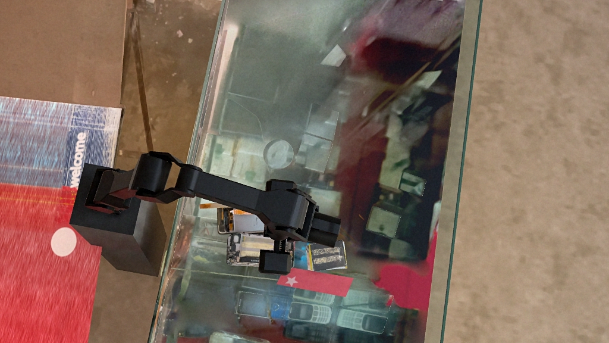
camera depth of point (239,236)	1.6 m
closest to lens, point (283,250) or point (151,255)	point (283,250)
camera range to point (252,237)	1.7 m
Euclidean distance point (273,223) to point (283,250)	0.2 m
